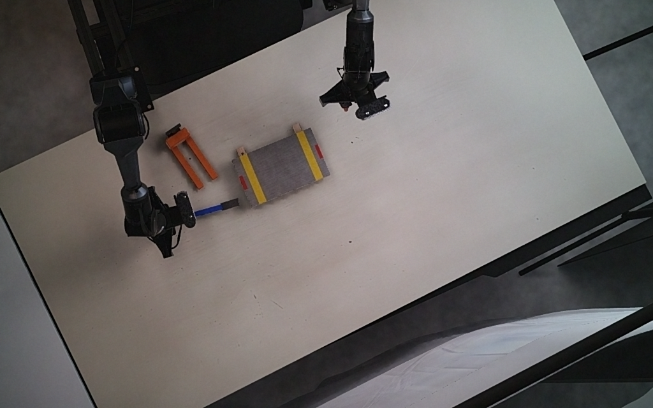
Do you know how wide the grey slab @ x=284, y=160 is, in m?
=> 0.12 m.
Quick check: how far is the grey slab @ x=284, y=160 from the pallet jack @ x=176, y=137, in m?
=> 0.26 m.
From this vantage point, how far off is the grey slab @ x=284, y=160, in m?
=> 2.89 m.
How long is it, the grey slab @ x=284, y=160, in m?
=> 0.20 m.
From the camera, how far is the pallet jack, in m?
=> 2.87 m.
